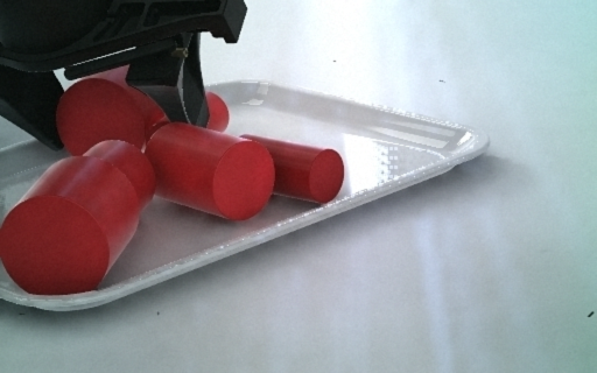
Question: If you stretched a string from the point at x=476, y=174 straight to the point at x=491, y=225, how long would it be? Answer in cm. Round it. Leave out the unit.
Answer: 7

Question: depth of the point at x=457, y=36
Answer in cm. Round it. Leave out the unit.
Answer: 119

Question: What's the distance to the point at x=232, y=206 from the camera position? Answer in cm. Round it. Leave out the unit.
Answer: 92

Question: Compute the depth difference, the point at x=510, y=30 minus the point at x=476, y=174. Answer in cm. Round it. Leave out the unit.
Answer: 23

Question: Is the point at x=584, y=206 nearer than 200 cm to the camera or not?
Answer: Yes.

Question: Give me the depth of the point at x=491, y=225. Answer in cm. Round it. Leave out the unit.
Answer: 90

